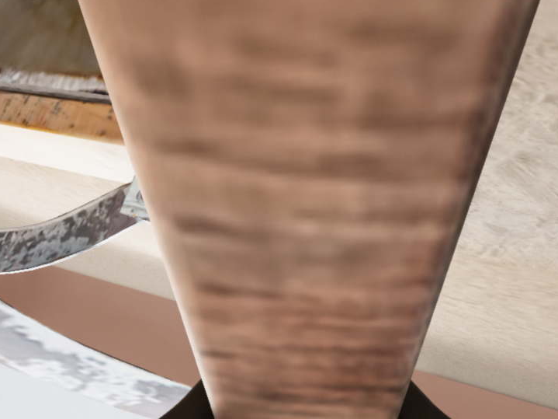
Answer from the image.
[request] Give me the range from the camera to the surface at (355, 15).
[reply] about 2.6 cm
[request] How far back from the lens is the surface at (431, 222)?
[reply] about 3.7 cm
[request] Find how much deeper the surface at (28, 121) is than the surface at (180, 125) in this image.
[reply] about 25.8 cm
